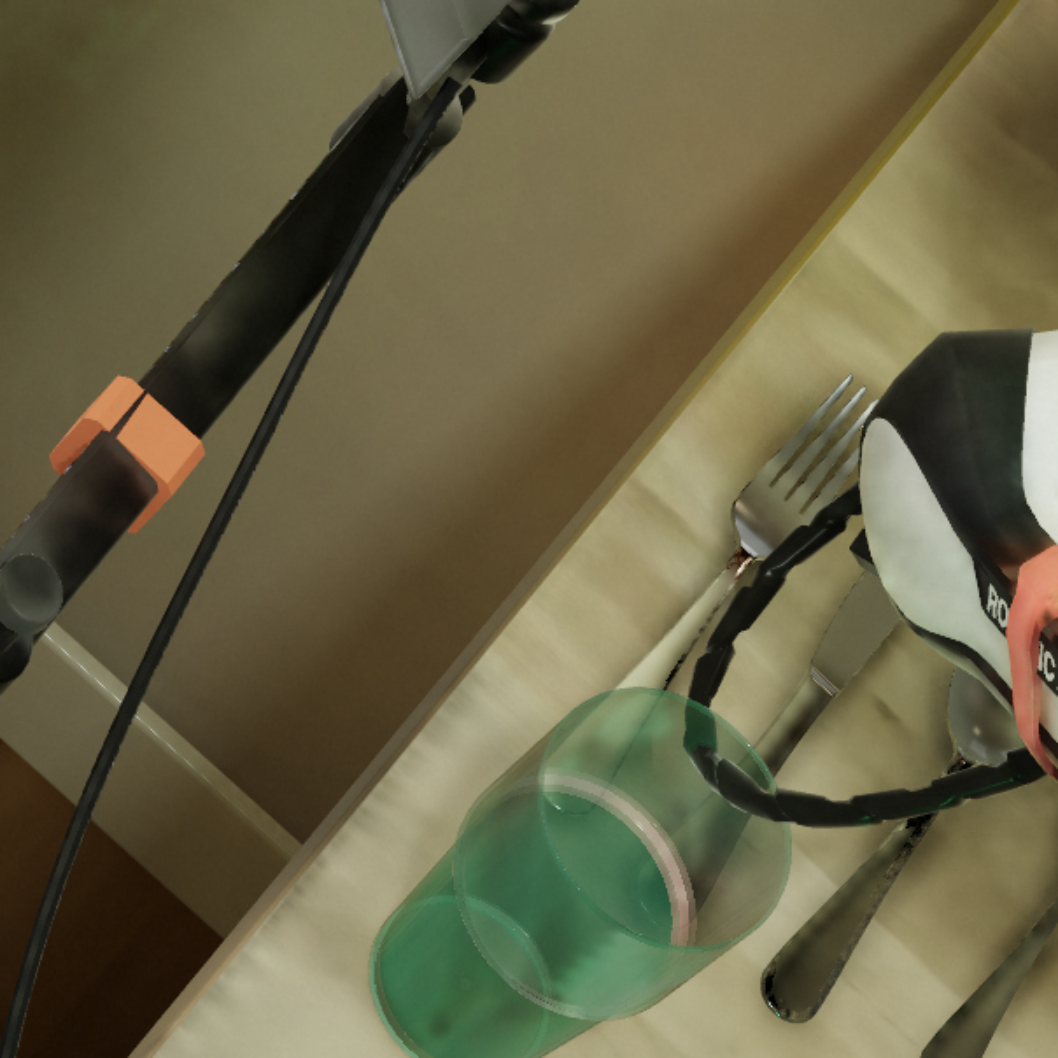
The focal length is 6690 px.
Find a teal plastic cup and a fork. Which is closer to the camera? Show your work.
Teal plastic cup: pixel (552, 929), depth ≈ 199.6 cm
Fork: pixel (759, 508), depth ≈ 225.3 cm
Comparison: 199.6 < 225.3
Closer to the camera: teal plastic cup
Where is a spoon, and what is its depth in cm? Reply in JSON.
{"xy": [817, 964], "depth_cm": 218.5}
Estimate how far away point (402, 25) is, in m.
1.736
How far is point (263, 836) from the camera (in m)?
3.113
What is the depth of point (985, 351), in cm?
193.4
